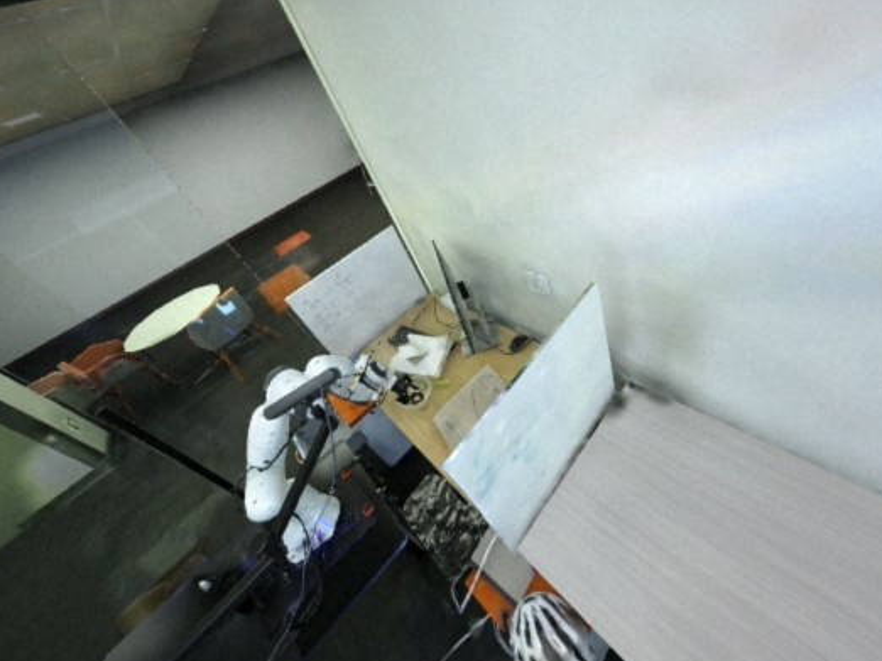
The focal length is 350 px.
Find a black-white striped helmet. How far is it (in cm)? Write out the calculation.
Location: (556, 631)
Edges: (510, 639), (590, 639)
Size in the image = 590 - 510 = 80 px
Real size ≈ 23.0 cm
Distance = focal length × real size / size in the image = 350 × 23.0 / 80 = 100.6 cm
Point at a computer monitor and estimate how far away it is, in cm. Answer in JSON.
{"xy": [462, 289], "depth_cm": 170.0}
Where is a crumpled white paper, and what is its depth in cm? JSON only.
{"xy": [413, 357], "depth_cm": 191.2}
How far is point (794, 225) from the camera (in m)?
0.733
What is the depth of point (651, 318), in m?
1.194
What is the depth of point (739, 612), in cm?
86.7
